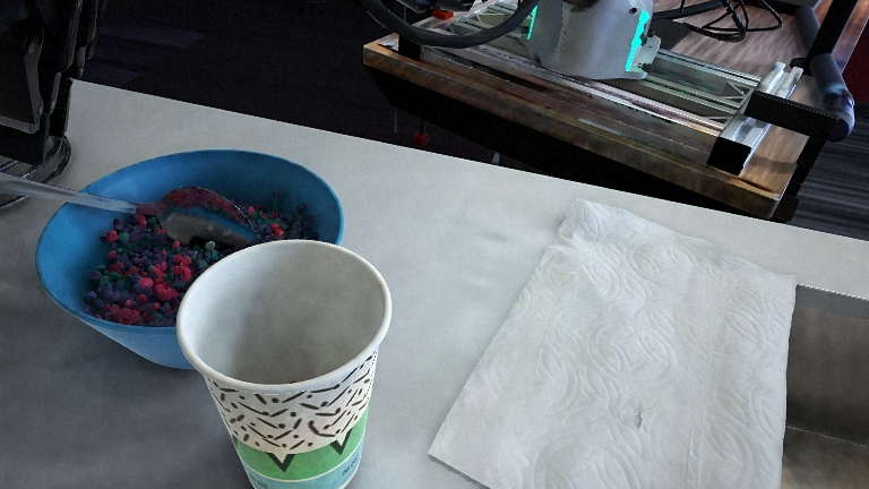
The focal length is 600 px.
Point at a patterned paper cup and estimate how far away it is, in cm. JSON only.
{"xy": [259, 322], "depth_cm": 30.1}
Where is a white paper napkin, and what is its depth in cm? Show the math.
Pixel: (655, 360)
Opposite edges: (492, 340), (787, 363)
Span in pixels = √((787 − 492)² + (363 − 340)²) = 296 px
True span ≈ 19.7 cm
Depth = focal length × true span / span in pixels = 600 × 19.7 / 296 = 39.9 cm
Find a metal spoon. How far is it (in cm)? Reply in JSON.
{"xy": [183, 216], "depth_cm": 40.3}
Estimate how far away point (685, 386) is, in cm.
37.8
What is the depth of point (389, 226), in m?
0.486
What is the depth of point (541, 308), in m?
0.423
